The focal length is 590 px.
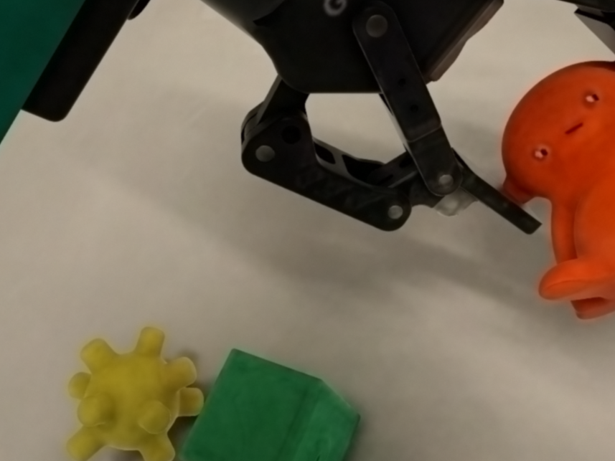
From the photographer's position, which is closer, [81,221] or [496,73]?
[496,73]

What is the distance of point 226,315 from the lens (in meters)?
0.379

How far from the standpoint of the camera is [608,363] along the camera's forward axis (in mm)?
273

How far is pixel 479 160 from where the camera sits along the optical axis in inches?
14.29

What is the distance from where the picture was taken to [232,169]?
1.487ft

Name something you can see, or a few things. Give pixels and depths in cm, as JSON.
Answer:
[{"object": "yellow spiky toy", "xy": [121, 391], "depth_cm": 31.0}, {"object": "green cube", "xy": [265, 416], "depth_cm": 26.8}]

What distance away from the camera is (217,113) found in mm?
501

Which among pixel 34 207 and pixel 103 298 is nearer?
pixel 103 298

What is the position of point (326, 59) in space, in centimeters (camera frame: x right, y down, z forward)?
(0.6, -4.9, 16.5)

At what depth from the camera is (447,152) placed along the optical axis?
181 mm

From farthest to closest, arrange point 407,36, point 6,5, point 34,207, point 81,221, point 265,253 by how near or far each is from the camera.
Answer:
point 34,207, point 81,221, point 265,253, point 407,36, point 6,5

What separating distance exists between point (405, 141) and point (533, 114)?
48 millimetres

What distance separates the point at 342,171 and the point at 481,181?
0.151 ft

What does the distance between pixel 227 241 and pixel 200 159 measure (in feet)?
0.314

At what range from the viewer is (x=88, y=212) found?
1.630 feet

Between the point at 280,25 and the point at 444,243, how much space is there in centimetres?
21.3

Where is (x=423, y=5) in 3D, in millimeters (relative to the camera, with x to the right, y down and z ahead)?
(32, -63, 159)

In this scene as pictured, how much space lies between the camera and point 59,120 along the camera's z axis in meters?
0.088
